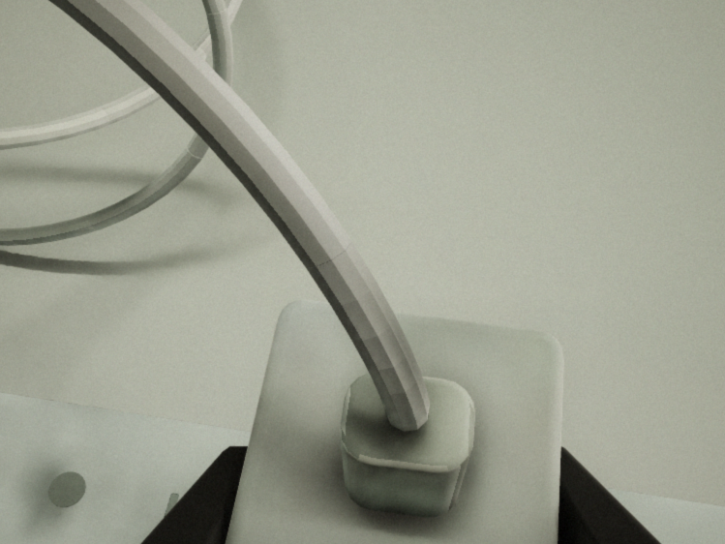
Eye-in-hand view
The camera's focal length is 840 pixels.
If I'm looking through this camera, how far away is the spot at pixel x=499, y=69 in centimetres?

About 23.8 cm

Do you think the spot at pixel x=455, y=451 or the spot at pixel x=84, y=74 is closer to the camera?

The spot at pixel x=455, y=451

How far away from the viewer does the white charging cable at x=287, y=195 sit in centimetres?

About 5.7 cm

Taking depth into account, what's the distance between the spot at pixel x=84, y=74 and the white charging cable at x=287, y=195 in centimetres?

About 20.5 cm

